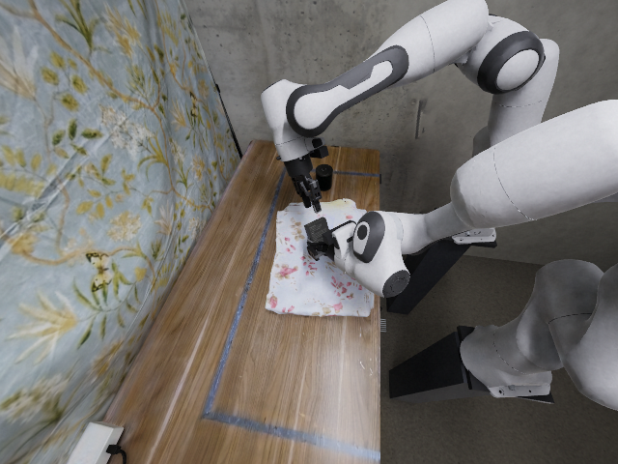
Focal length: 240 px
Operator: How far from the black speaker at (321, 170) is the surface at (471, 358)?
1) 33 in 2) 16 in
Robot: 1
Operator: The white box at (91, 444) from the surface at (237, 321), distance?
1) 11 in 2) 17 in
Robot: 2
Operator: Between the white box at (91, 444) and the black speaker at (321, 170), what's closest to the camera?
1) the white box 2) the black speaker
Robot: 1
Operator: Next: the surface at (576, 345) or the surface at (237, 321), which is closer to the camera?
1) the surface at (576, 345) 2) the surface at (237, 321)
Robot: 1
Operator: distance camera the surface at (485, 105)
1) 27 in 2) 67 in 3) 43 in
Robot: 3
